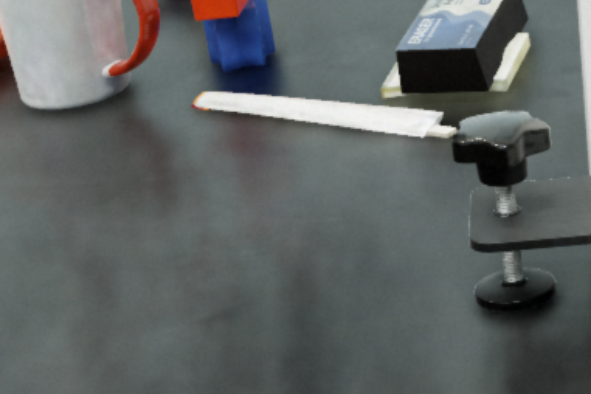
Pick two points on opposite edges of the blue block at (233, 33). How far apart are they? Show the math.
Actual size ≈ 4.3 cm
Edges: (206, 39), (271, 27)
Size in the image = √((271 - 206)² + (39 - 27)²) = 66 px
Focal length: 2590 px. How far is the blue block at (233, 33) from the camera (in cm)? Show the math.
Distance = focal length · actual size / size in the image = 2590 · 4.3 / 66 = 168.7 cm
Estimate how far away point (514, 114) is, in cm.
127.8
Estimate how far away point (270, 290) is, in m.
1.36
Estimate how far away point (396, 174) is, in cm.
148.0
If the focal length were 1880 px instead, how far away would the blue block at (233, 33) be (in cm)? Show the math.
Distance = focal length · actual size / size in the image = 1880 · 4.3 / 66 = 122.5 cm
